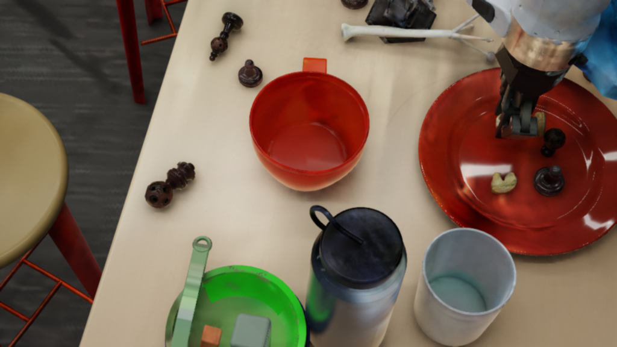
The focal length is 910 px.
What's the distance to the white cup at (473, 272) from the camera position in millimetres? 994 millimetres.
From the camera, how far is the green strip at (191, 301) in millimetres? 930 millimetres.
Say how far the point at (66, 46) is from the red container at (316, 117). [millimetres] 1434 millimetres.
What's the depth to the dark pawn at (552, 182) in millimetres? 1066 millimetres.
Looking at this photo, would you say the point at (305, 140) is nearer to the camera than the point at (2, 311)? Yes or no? Yes.
